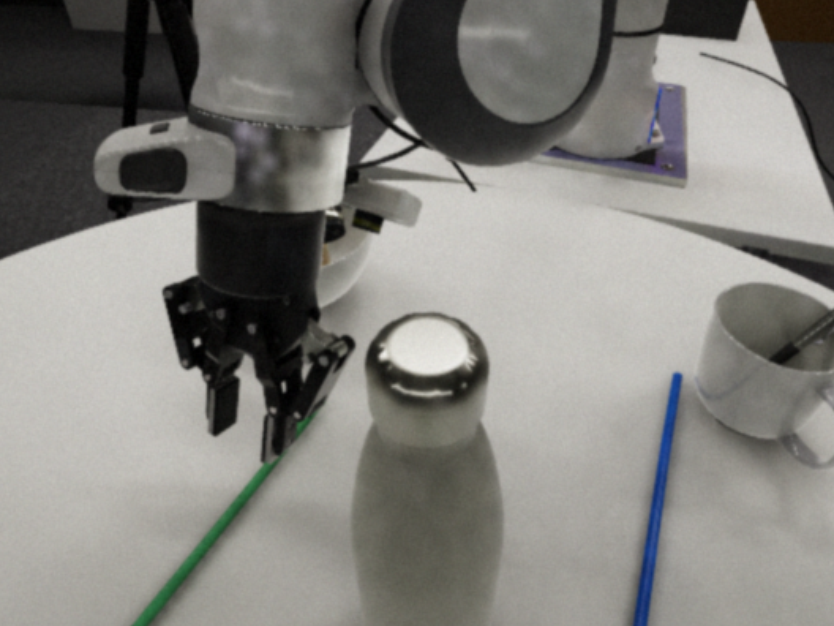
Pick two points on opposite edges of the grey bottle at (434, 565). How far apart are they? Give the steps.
Actual size ≈ 6.3 cm
Edge pixels: (353, 565), (500, 565)
Apparent size = 500 − 353 = 147 px
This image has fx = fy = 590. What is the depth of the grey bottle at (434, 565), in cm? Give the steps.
Distance from the camera = focal length × actual size / apparent size = 590 × 6.3 / 147 = 25.3 cm
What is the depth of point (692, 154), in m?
0.841
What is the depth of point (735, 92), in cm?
102.1
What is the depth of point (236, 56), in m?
0.288
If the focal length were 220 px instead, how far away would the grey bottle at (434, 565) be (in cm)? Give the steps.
Distance from the camera = focal length × actual size / apparent size = 220 × 6.3 / 147 = 9.4 cm
